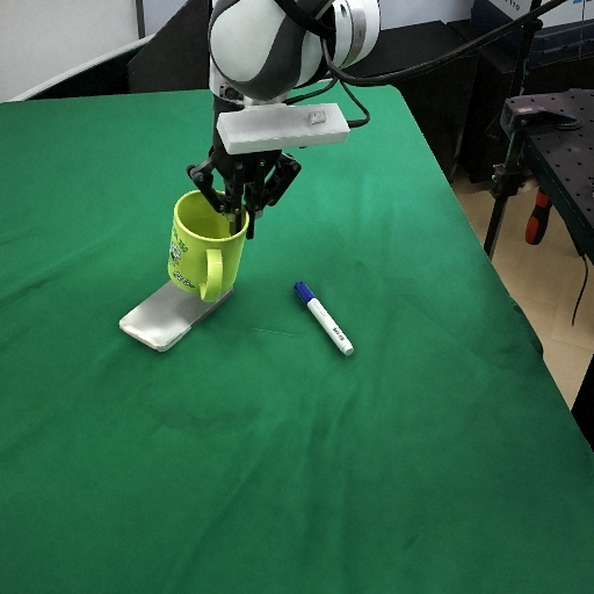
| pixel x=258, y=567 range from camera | 35.2 inches |
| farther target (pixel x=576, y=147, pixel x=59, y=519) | pixel x=576, y=147 |
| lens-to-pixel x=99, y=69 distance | 79.3 inches |
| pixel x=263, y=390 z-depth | 41.7 inches |
